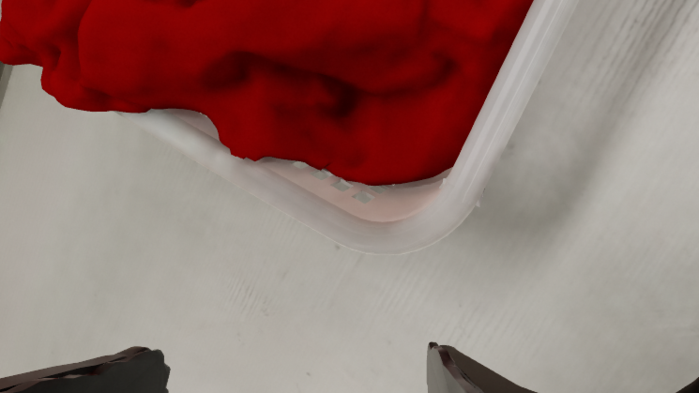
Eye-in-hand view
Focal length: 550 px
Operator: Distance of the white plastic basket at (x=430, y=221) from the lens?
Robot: ~19.2 cm
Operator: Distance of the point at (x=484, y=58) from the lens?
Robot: ~21.9 cm
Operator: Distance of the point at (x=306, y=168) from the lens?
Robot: ~23.8 cm
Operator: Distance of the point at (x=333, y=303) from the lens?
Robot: ~34.9 cm
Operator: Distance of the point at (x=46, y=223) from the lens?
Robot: ~47.0 cm
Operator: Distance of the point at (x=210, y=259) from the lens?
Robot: ~39.3 cm
